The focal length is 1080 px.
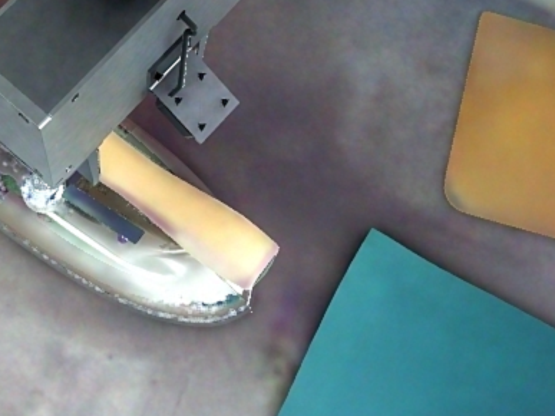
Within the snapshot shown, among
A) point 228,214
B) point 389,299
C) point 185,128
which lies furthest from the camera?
point 389,299

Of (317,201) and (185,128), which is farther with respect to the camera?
(317,201)

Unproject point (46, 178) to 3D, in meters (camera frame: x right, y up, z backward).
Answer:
(-0.099, 0.013, -0.462)

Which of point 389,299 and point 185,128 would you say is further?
point 389,299

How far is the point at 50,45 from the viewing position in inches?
15.93

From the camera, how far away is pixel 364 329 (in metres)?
0.736

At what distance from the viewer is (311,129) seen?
2.555ft

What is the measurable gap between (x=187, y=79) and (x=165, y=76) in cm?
1.0

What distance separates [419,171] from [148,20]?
1.310 ft

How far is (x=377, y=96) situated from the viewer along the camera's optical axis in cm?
79.2

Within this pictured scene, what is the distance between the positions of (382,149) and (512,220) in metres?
0.105

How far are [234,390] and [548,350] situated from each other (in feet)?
0.709

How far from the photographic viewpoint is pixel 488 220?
0.778 m

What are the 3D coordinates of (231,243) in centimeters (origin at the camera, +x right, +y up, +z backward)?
(-2.6, -2.0, -61.3)

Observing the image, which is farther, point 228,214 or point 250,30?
point 250,30

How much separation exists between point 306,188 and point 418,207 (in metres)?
0.081

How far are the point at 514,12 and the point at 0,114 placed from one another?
50.5 cm

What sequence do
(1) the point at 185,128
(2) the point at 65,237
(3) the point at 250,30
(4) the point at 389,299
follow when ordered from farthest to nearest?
(3) the point at 250,30 → (4) the point at 389,299 → (2) the point at 65,237 → (1) the point at 185,128

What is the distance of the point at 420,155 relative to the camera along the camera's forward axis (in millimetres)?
785

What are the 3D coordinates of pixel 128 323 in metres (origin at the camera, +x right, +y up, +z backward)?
(-0.100, -0.078, -0.724)

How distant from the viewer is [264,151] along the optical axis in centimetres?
77.0

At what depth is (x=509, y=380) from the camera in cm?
74.3

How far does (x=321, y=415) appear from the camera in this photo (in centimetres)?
71.9
